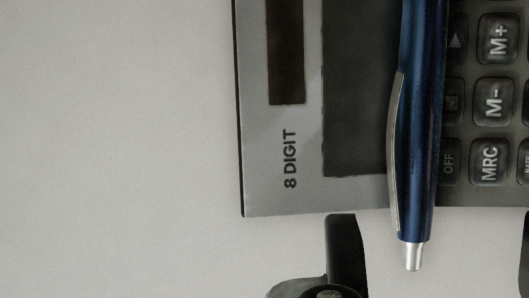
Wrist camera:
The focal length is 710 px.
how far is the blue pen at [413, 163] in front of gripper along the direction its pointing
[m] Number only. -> 0.036
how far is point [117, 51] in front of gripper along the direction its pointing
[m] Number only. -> 0.080
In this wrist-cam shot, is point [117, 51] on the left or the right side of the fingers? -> left
